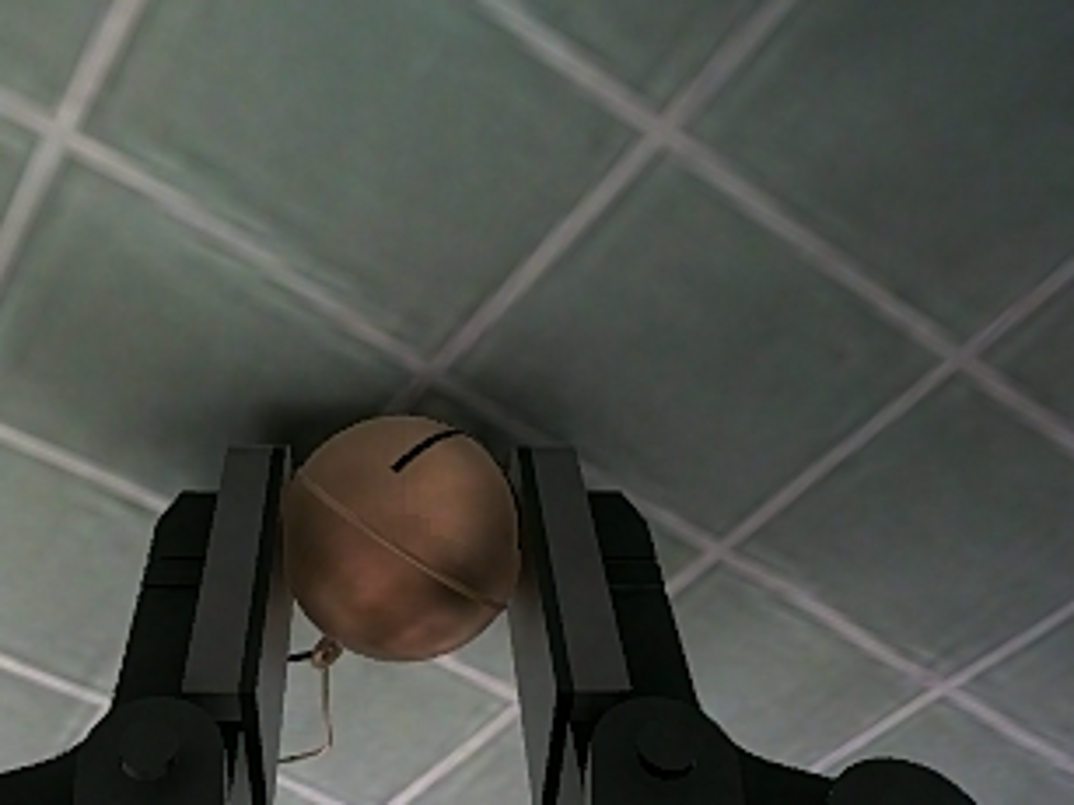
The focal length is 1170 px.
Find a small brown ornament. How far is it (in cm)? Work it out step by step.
Location: (400, 516)
Edge pixels: (290, 589), (510, 595)
Span in the image = √((510 − 290)² + (595 − 589)²) = 220 px
Actual span ≈ 2.3 cm
Distance from the camera = focal length × actual span / span in the image = 1170 × 2.3 / 220 = 12.2 cm
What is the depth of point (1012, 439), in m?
0.14
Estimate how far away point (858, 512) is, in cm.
14.8
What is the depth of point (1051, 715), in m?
0.17
